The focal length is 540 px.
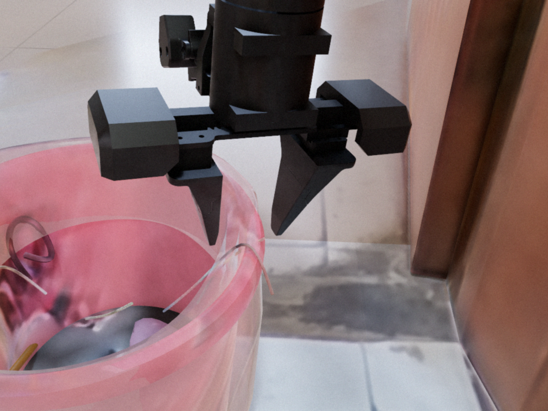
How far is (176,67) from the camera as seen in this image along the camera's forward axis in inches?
13.09

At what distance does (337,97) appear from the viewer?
0.34m

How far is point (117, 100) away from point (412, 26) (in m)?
0.89

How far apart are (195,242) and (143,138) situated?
164 mm

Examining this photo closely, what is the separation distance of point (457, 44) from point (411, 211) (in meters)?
0.25

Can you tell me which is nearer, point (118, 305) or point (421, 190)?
point (118, 305)

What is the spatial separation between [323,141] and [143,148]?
115 millimetres

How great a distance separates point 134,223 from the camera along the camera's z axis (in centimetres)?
43.6

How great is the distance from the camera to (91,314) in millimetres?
467

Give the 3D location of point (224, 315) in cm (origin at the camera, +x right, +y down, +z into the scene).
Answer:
(-2.5, 5.6, 27.5)

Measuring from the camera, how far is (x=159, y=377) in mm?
257

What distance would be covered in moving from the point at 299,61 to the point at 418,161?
0.39 meters

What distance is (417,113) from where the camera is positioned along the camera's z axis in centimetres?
73.9

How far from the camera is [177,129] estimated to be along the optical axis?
300 mm

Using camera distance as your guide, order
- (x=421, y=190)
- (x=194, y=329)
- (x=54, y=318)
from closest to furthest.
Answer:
(x=194, y=329)
(x=54, y=318)
(x=421, y=190)

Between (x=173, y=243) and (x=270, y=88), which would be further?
(x=173, y=243)

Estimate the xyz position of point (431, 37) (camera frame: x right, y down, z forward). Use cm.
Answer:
(19.8, -21.2, 68.8)

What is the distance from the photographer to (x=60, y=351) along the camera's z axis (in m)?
0.43

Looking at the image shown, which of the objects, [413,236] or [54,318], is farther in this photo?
[413,236]

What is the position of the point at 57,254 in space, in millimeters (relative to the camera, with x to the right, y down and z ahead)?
(-172, 39, 428)

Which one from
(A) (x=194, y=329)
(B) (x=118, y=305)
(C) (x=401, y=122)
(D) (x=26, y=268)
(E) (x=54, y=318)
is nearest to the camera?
(A) (x=194, y=329)

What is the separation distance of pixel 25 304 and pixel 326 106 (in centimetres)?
27.6

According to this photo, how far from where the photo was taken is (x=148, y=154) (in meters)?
0.27
